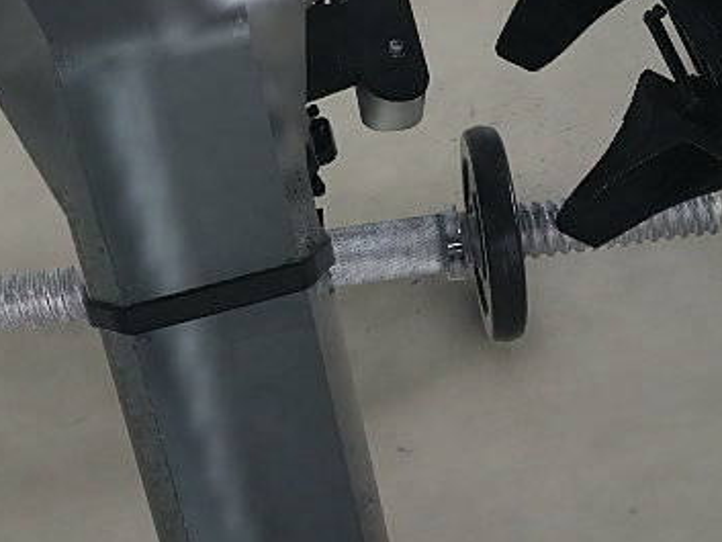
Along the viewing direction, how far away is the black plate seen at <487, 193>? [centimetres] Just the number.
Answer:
64.3
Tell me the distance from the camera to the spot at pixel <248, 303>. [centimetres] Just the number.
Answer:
26.0
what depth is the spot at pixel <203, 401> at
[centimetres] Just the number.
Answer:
26.7
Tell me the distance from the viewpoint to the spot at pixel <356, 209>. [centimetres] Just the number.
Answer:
76.9
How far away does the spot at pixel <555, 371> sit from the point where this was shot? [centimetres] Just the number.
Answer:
69.5
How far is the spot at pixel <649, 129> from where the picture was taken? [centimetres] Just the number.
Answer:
54.2
